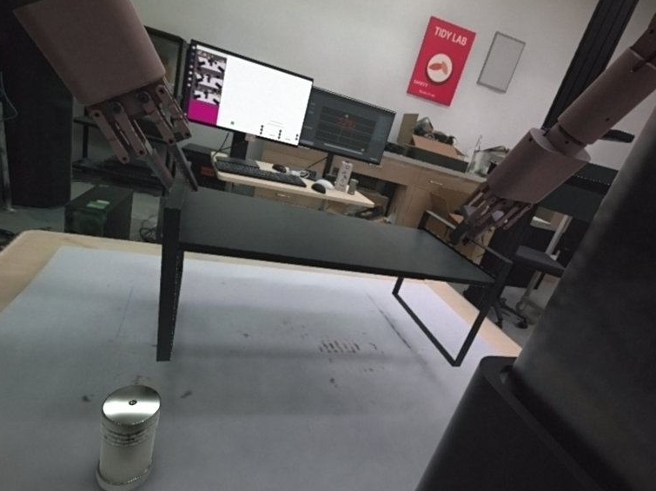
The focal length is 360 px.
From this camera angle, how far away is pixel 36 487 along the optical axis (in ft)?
0.95

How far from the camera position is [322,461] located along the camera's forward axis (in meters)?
0.38

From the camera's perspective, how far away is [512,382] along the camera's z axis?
0.14 meters

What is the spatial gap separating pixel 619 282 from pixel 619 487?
0.06 m

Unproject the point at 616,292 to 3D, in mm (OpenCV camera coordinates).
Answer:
(91, 15, 113)

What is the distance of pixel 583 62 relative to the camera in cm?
136.5

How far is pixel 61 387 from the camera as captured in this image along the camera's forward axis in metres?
0.38

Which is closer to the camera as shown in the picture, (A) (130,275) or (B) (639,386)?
(B) (639,386)

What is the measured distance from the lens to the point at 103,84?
0.33 metres

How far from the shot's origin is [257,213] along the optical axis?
1.621 ft

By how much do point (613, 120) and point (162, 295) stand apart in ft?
1.64

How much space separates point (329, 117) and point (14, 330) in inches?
70.97

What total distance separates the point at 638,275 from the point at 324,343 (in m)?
0.50

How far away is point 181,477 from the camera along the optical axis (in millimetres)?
325

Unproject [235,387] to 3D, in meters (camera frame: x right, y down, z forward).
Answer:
(-0.114, 0.174, 0.440)

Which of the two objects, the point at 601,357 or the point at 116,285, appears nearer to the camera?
the point at 601,357

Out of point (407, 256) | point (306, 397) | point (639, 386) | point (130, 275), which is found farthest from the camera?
point (130, 275)
